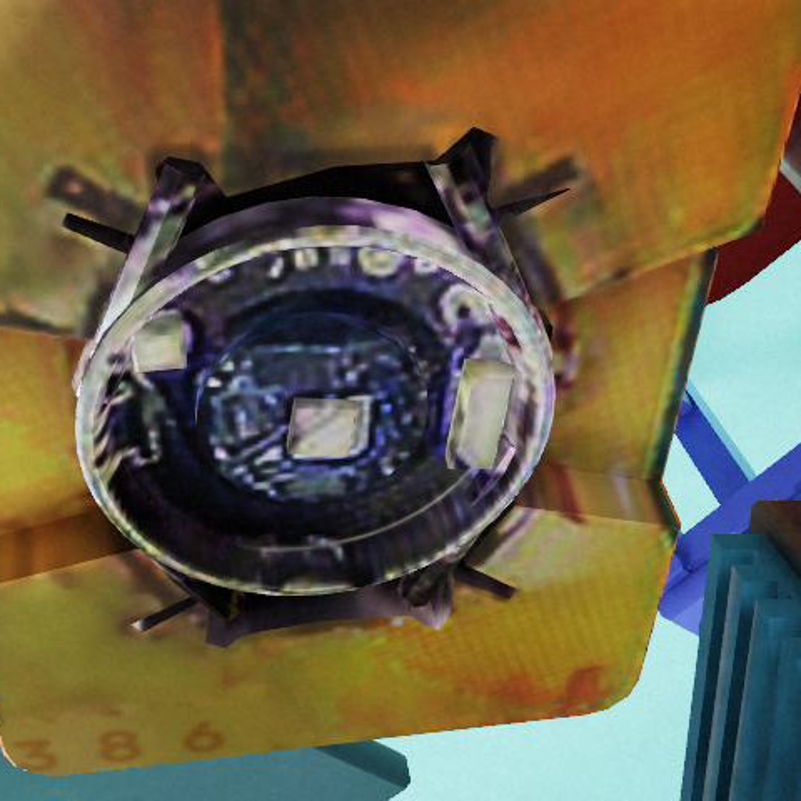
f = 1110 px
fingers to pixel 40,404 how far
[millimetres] Distance is 38 millimetres.
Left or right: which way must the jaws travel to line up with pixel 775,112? Going by the photo, right.
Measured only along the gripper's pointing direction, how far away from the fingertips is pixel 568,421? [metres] Roughly 0.040 metres.
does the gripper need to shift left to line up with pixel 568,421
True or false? False
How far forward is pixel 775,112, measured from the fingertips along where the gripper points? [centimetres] About 2.4 centimetres, forward only.
